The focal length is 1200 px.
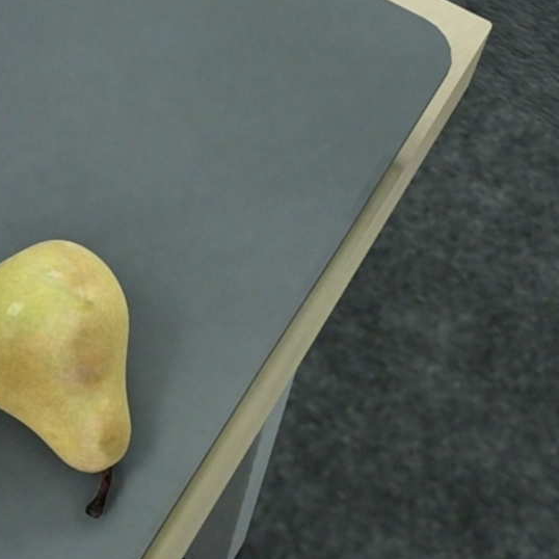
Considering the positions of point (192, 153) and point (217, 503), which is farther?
point (217, 503)

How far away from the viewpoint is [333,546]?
1.284 meters

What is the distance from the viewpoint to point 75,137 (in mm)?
554

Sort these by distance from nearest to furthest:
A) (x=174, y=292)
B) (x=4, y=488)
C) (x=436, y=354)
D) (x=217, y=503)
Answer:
1. (x=4, y=488)
2. (x=174, y=292)
3. (x=217, y=503)
4. (x=436, y=354)

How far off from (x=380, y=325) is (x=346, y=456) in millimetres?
173

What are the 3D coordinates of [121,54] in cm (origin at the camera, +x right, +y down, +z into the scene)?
(-7.6, -10.8, 58.1)

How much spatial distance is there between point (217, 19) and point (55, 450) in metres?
0.246

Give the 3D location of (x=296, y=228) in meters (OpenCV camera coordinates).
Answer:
(0.008, -0.023, 0.544)

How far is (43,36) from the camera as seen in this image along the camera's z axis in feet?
1.906

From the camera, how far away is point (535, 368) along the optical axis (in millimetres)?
1420

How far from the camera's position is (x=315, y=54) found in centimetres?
59.6

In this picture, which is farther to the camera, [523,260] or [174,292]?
[523,260]

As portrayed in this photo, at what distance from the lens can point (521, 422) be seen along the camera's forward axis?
138.3cm

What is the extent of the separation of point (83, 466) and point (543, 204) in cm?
117.2

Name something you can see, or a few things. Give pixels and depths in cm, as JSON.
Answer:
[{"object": "yellow pear", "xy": [21, 339], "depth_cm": 43.0}]

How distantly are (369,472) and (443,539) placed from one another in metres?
0.108

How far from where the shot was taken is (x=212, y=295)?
52.2 centimetres

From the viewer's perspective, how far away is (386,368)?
1.397m
